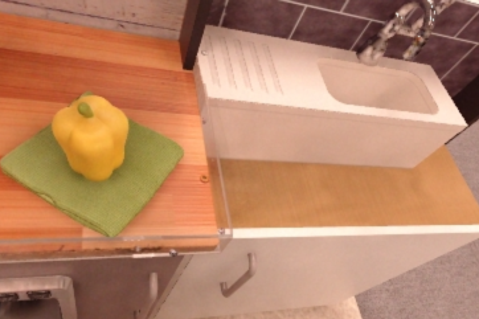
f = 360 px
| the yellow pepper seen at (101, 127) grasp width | 4.9 cm |
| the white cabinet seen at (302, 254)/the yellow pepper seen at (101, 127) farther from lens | the white cabinet |
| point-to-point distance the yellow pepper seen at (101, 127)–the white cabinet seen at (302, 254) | 33.0 cm |
